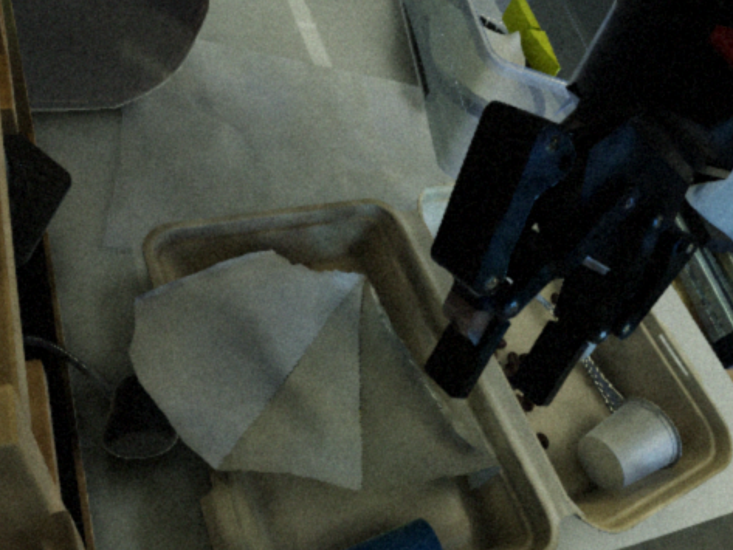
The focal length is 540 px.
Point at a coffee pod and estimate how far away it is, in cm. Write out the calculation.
Position in the image: (608, 445)
Endpoints: (582, 465), (671, 421)
Span in the image = √((671 - 582)² + (465 - 421)²) = 99 px
Physical span ≈ 6.0 cm
Distance = focal length × physical span / span in the image = 540 × 6.0 / 99 = 32.7 cm
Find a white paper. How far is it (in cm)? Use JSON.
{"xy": [185, 333], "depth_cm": 24.7}
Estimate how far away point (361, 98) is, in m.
0.450
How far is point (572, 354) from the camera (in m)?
0.250
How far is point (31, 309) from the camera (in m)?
0.245
